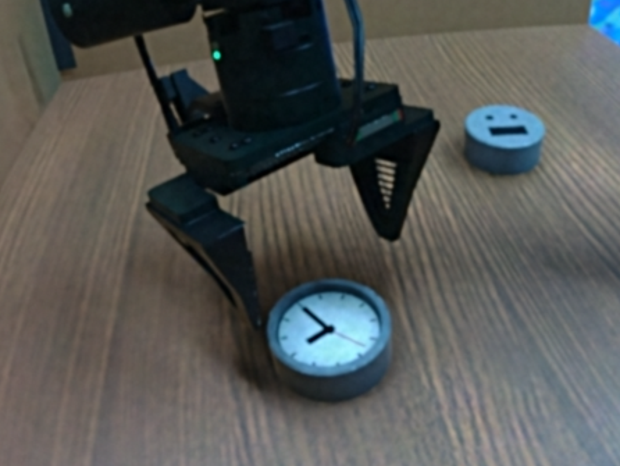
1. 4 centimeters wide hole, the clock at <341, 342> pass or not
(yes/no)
No
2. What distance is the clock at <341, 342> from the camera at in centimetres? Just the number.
32.0
